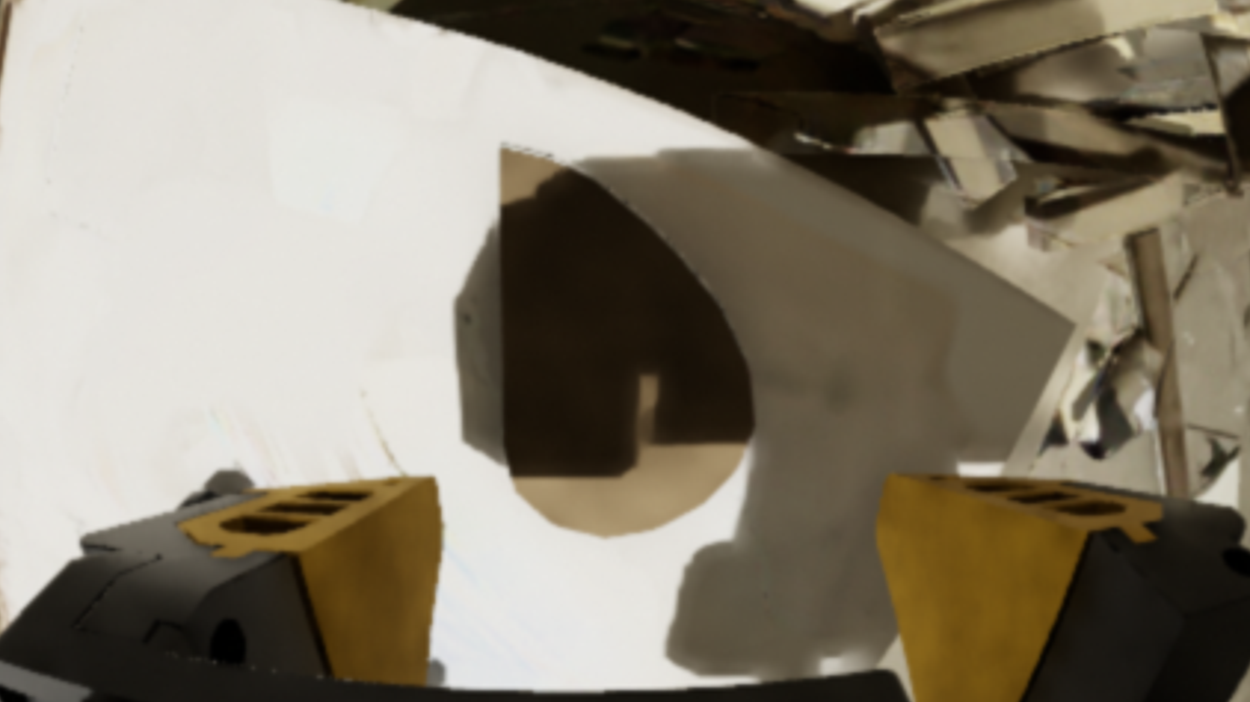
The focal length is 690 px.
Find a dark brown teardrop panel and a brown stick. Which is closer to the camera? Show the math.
Dark brown teardrop panel: at (617, 413), depth ≈ 15.4 cm
Brown stick: at (1171, 433), depth ≈ 45.6 cm
Comparison: 15.4 < 45.6
Closer to the camera: dark brown teardrop panel
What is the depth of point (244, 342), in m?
0.152
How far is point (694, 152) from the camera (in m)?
0.140
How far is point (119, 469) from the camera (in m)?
0.163
